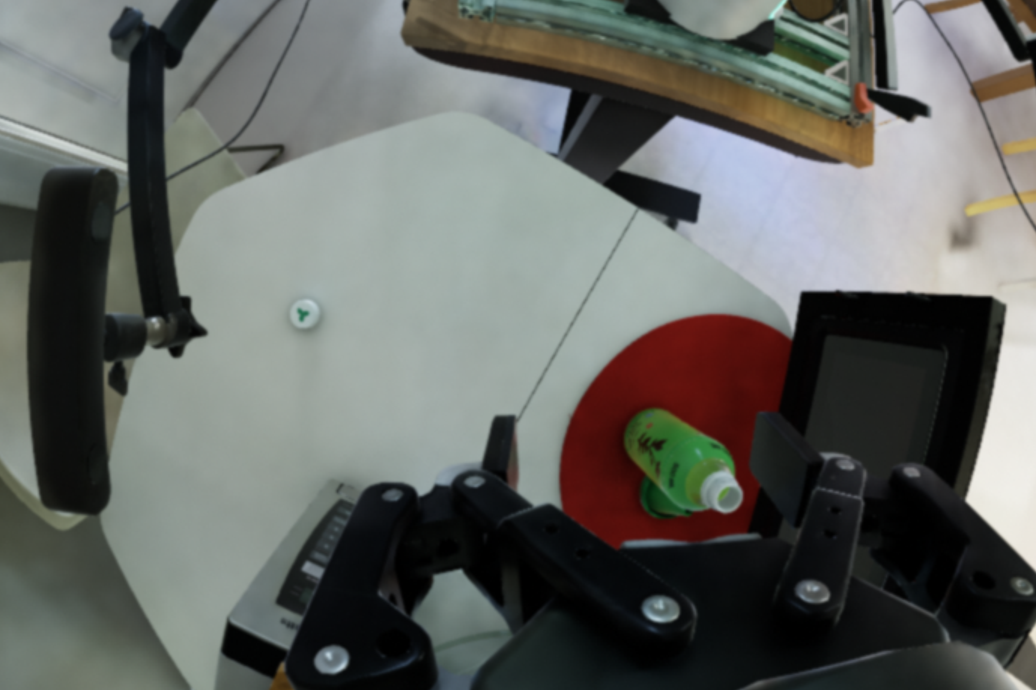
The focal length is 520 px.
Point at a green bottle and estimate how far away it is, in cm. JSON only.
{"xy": [696, 474], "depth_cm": 41.9}
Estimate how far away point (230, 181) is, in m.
0.672
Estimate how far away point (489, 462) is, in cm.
12.9
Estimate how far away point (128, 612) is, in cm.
57.7
